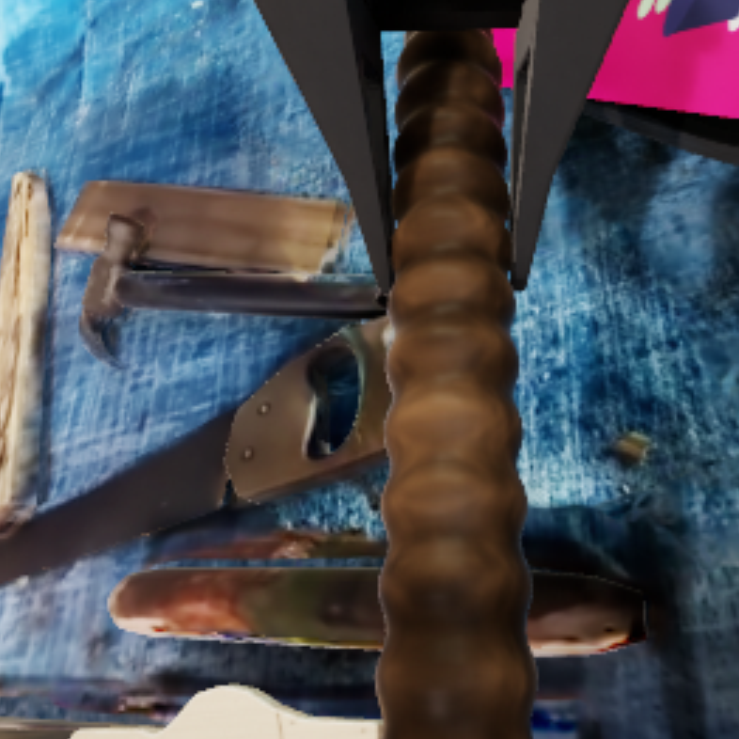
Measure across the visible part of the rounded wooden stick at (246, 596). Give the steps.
True size ≈ 4.0 cm
Opposite edges: (246, 567), (246, 642)
Apparent size = 642 − 567 = 75 px
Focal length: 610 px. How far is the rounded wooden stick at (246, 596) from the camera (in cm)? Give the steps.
Distance = focal length × true size / apparent size = 610 × 4.0 / 75 = 32.5 cm
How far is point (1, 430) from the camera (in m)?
0.475
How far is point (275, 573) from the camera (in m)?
0.347
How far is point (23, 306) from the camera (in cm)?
52.6
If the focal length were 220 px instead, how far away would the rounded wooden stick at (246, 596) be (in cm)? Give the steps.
Distance = focal length × true size / apparent size = 220 × 4.0 / 75 = 11.7 cm
